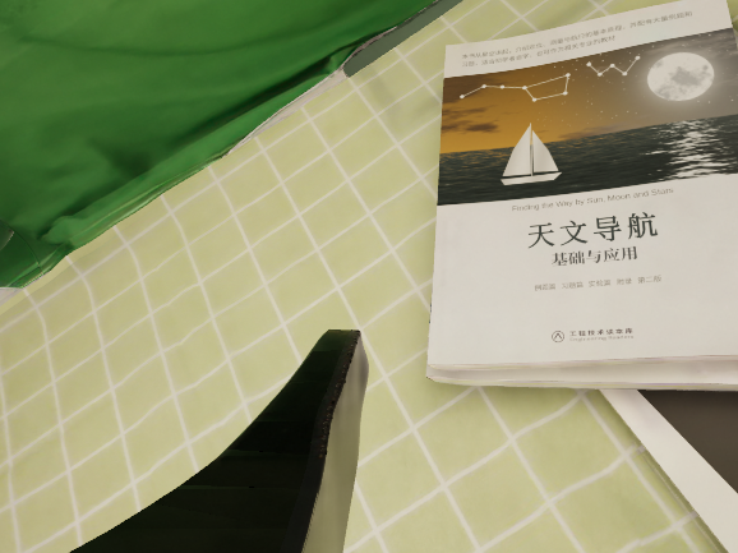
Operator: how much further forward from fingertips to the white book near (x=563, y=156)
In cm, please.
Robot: 26.8 cm.
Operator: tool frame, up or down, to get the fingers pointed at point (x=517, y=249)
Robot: To aim directly at point (x=517, y=249), the end effector must shift, in its own frame, down.
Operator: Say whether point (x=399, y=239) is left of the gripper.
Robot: yes
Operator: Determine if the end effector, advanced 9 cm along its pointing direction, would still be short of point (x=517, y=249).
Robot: yes
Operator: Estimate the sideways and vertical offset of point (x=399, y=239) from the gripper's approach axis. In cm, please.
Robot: To center point (x=399, y=239) on the tool axis, the gripper moves 4.0 cm to the left and 11.0 cm down.
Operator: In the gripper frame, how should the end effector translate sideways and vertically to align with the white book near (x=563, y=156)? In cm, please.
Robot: It's 6.2 cm to the right and 3.8 cm down.
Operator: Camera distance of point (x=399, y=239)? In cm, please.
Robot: It's 43.9 cm away.
